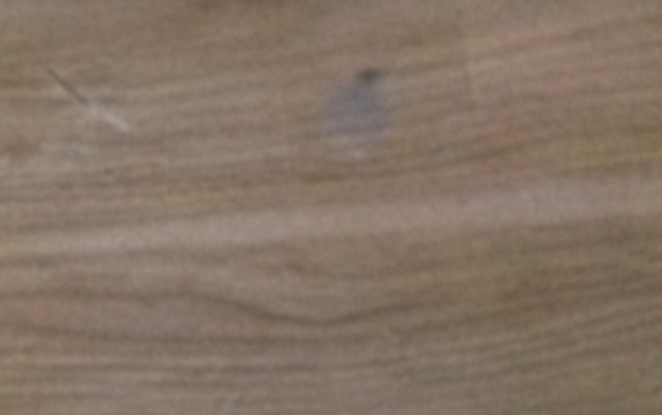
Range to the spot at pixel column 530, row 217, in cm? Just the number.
43
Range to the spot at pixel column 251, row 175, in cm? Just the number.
44
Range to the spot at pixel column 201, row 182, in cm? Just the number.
44
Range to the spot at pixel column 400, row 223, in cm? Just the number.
43
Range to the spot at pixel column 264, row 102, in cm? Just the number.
45
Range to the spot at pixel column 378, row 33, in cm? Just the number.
46
